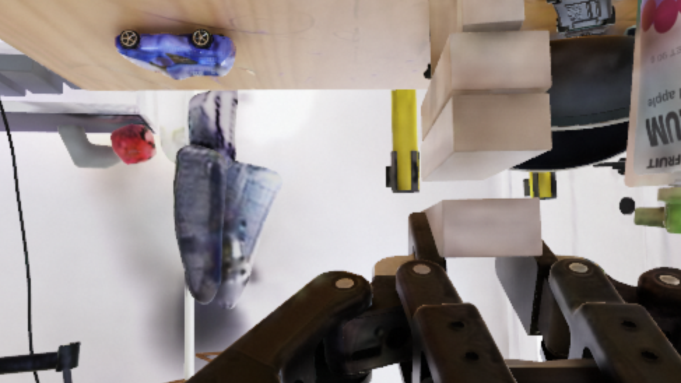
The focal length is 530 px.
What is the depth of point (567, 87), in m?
0.326
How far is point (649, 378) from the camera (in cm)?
8.2
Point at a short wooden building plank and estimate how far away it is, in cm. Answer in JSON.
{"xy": [469, 129], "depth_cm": 13.3}
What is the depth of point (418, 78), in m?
0.437
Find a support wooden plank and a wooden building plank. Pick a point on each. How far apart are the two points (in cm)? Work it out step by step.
Support wooden plank: pixel (484, 6), depth ≈ 12.6 cm
Wooden building plank: pixel (505, 220), depth ≈ 13.1 cm
Difference across the image ≈ 5.2 cm
Depth difference = 13.1 - 12.6 = 0.5 cm
Straight-line distance = sqrt(difference across the image^2 + depth difference^2) = sqrt(5.2^2 + 0.5^2) = 5.2 cm
